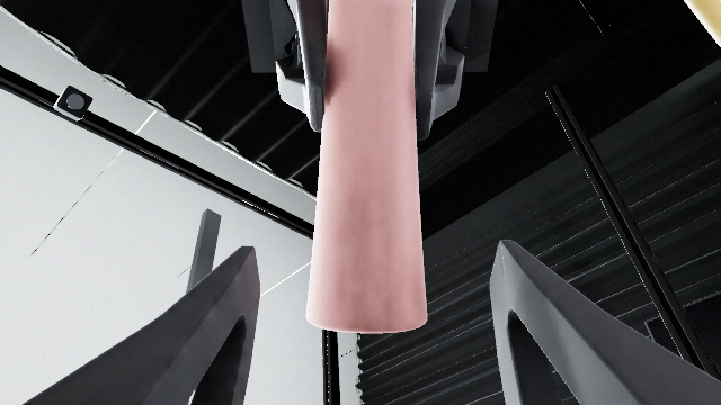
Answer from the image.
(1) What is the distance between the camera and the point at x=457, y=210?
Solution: Around 196 cm
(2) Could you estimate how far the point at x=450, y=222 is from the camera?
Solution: Around 197 cm
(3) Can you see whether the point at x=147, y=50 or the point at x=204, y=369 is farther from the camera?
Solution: The point at x=147, y=50
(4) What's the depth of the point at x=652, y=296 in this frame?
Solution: Around 106 cm
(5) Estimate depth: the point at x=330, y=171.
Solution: Around 12 cm
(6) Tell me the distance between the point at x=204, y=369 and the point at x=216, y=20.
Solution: Around 170 cm
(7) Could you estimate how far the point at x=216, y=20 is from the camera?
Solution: Around 161 cm
